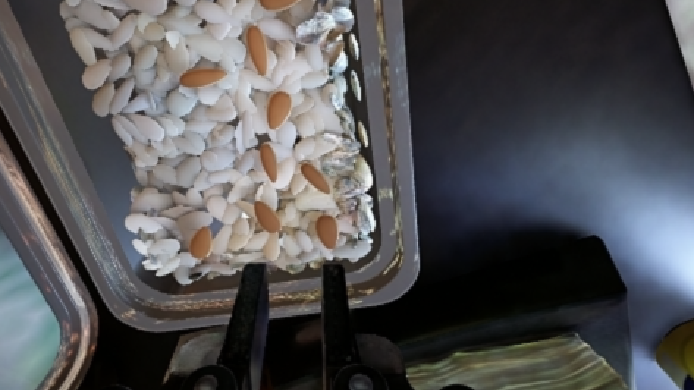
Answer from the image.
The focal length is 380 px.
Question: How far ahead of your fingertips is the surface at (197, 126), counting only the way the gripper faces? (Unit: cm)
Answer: The surface at (197, 126) is 4.8 centimetres ahead.

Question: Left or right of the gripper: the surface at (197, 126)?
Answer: Left, no doubt.

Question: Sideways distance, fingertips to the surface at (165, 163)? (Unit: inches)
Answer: Best guess: 2.3 inches left.

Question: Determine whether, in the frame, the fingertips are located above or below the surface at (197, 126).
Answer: In the frame, the fingertips are below the surface at (197, 126).

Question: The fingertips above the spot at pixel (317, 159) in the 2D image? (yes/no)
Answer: No.

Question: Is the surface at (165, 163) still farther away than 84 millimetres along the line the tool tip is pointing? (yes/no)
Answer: no

